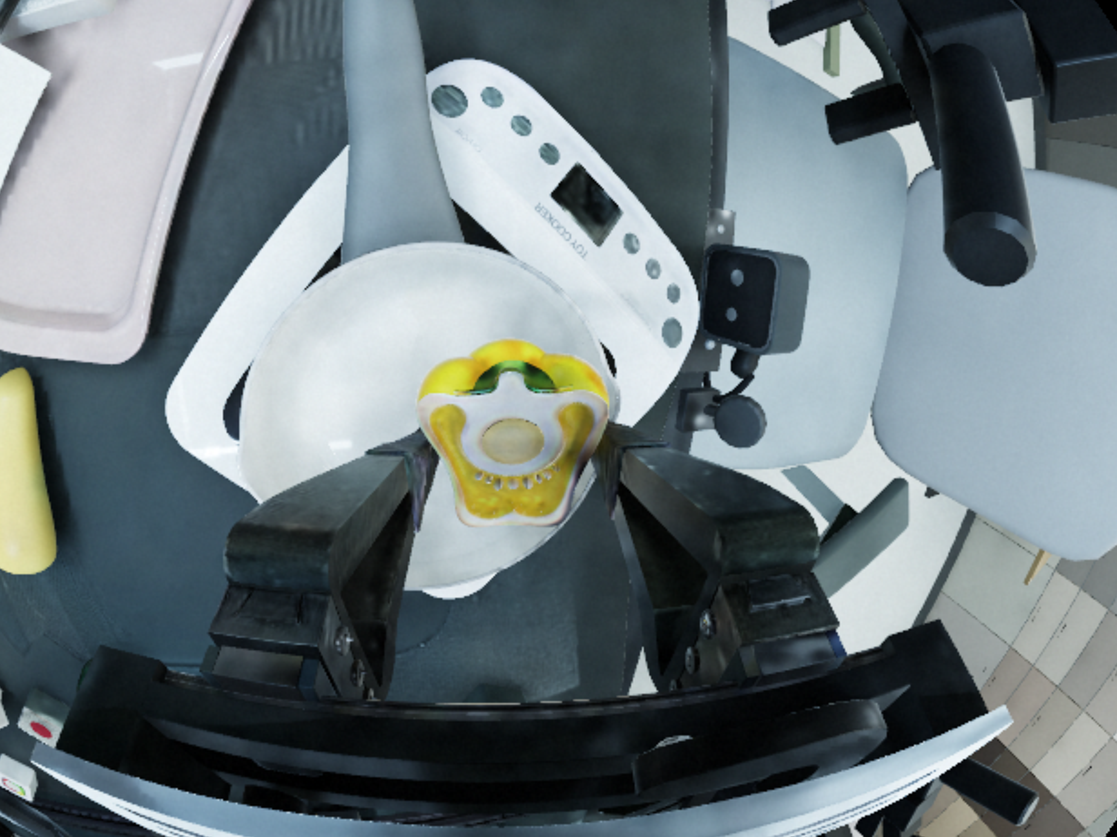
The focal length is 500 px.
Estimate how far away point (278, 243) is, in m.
0.143
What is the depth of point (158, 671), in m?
0.060
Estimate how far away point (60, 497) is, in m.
0.176
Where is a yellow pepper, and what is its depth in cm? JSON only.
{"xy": [541, 439], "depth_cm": 12.8}
